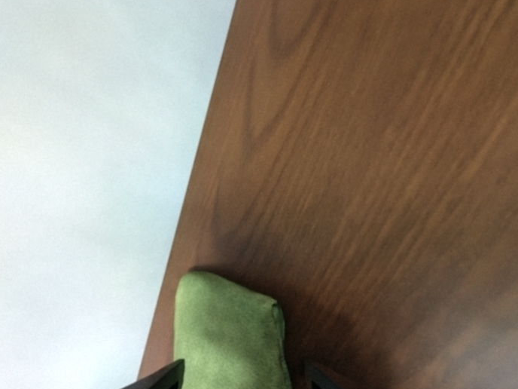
To line the gripper up with the surface at (166, 110), it needs to move 95 mm to the left.
The lateral correction needed for the surface at (59, 326) is to the left.
Along the gripper's pointing direction, the surface at (166, 110) lies ahead of the fingertips by 62 mm.
The distance between the lens and the surface at (59, 326) is 236 mm.
